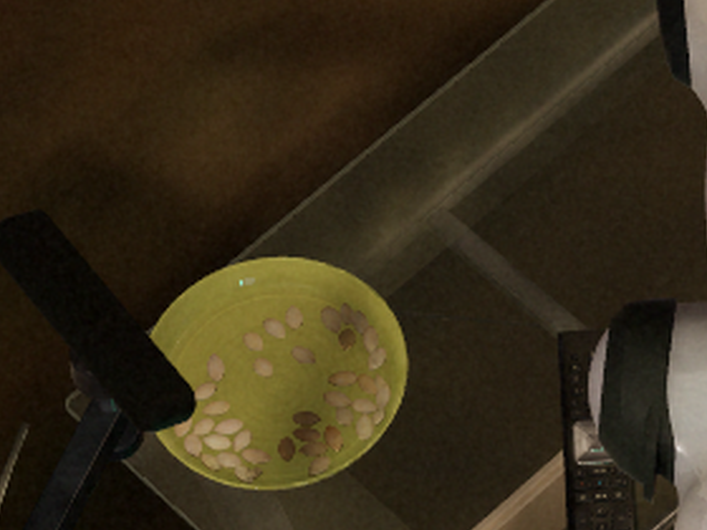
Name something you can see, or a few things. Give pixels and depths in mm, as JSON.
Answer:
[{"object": "yellow dish", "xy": [241, 299], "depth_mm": 4566}]

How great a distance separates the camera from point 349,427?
450.3 centimetres

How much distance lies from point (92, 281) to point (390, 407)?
1.799 feet

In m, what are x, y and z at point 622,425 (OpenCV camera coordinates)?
(0.158, 0.094, 3.817)

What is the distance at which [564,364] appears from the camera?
4.487m

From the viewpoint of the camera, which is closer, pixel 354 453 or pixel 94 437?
pixel 94 437

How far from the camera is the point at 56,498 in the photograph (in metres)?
4.017

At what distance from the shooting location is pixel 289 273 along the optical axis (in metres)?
4.563

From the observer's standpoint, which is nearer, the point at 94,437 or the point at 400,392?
the point at 94,437

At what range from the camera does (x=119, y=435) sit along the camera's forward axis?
160.18 inches

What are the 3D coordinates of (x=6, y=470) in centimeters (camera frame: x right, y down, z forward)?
(-21.1, 12.5, 395.8)

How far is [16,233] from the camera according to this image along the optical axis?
13.134 feet

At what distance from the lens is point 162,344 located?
4.543 m

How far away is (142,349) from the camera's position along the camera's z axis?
3.969 meters

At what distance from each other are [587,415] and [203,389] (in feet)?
0.894

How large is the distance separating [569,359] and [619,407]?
67.3 cm

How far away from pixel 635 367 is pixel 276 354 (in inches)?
29.83
